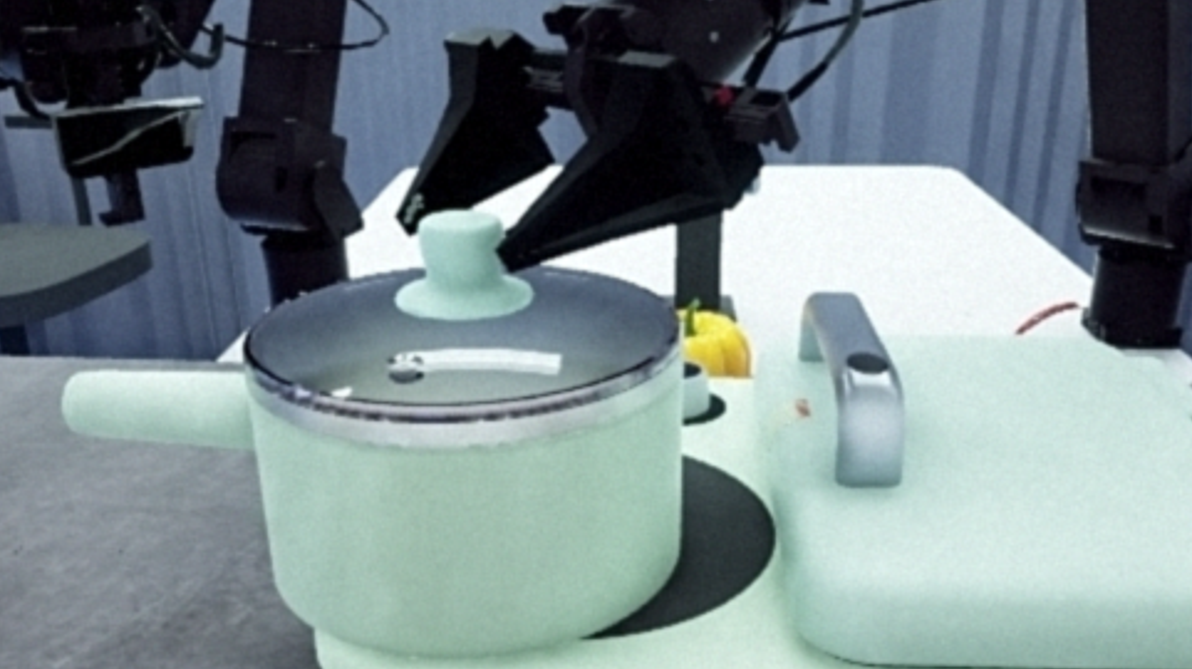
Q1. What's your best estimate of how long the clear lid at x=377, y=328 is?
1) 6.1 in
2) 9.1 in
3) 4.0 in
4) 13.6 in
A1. 1)

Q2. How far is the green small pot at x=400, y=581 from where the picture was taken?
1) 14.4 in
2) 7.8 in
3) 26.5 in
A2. 1)

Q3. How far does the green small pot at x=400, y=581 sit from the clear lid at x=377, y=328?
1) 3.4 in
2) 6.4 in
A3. 1)

